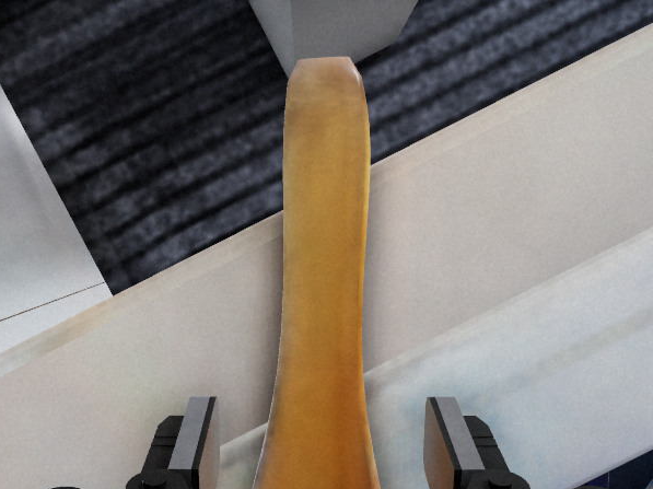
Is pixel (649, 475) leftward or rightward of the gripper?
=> Confirmed: right.
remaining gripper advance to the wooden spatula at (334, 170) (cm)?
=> The wooden spatula at (334, 170): 2.6 centimeters.
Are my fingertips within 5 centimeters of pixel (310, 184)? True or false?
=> false
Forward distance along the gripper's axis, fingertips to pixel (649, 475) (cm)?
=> Estimated 19.1 centimeters.
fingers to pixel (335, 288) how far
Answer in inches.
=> I'd put it at 1.5 inches.
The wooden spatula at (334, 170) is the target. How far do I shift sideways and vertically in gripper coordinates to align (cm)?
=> It's 0.3 centimeters to the right and 6.4 centimeters up.
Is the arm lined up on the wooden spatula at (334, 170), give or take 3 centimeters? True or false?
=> false
